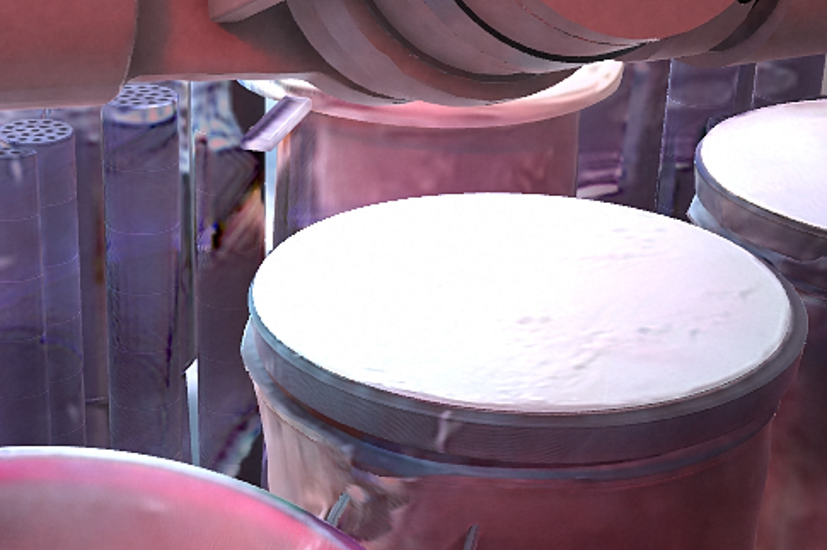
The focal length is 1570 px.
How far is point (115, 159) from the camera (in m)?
1.817
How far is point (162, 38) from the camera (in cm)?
53.0
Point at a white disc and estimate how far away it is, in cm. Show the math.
Pixel: (413, 315)
Edges: (254, 294), (791, 312)
Apparent size = √((791 - 254)² + (312 - 294)²) = 537 px
True size ≈ 38.2 cm
Distance from the camera = focal length · true size / apparent size = 1570 · 38.2 / 537 = 111.7 cm
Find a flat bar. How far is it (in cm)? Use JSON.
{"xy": [261, 133], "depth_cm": 141.5}
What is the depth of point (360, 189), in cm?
159.2
